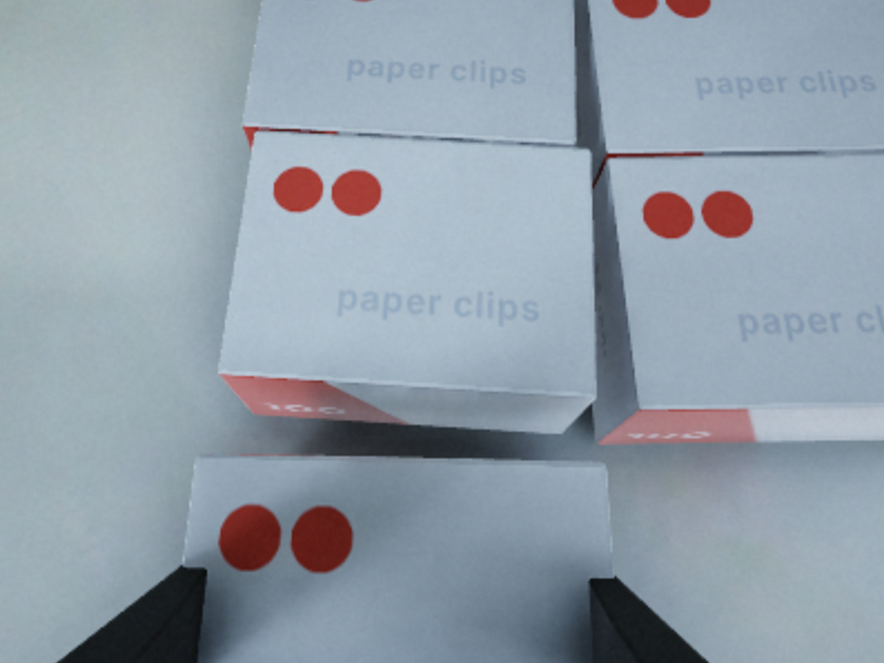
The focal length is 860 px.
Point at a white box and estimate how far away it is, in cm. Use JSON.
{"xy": [435, 570], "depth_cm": 10.0}
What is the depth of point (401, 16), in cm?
13.8
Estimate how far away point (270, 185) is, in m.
0.126
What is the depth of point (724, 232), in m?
0.123
